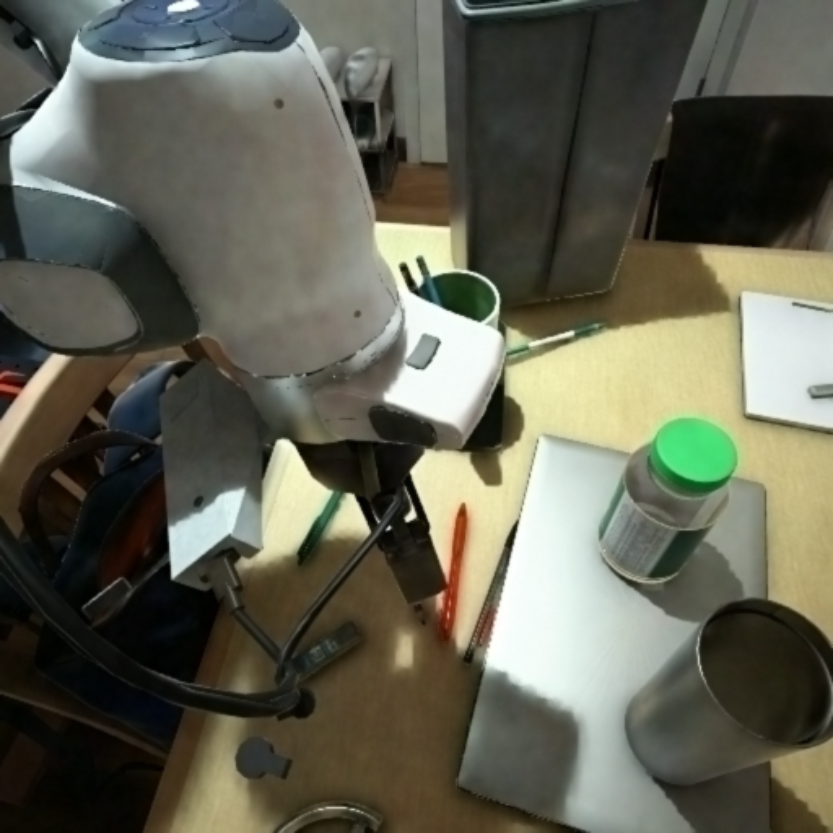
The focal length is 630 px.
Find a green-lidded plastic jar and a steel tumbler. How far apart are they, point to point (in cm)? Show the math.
Green-lidded plastic jar: at (635, 534), depth ≈ 51.3 cm
Steel tumbler: at (758, 667), depth ≈ 41.5 cm
Gap in the image plane ≈ 8.5 cm
Depth gap = 51.3 − 41.5 = 9.8 cm
Straight-line distance = √(gap in the image plane² + depth gap²) = √(8.5² + 9.8²) = 13.0 cm
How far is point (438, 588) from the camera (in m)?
0.38
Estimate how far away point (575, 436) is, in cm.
69.6
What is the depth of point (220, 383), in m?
0.35
